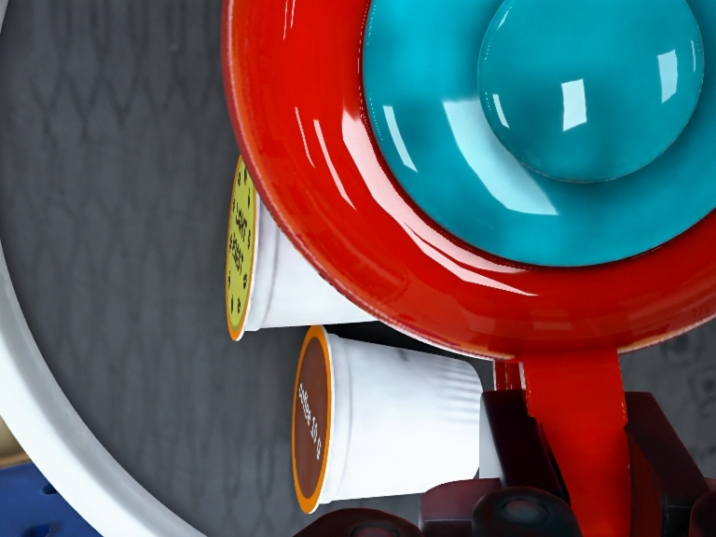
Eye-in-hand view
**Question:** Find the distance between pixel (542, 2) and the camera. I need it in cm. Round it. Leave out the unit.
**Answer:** 12

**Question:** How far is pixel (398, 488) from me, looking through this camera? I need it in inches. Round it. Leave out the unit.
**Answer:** 11

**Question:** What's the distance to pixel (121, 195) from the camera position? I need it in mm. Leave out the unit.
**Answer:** 283

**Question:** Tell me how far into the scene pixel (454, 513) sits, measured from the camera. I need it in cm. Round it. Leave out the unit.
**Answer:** 13

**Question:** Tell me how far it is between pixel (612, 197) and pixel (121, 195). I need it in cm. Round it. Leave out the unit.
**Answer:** 17

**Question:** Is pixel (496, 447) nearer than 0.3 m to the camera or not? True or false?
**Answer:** True.

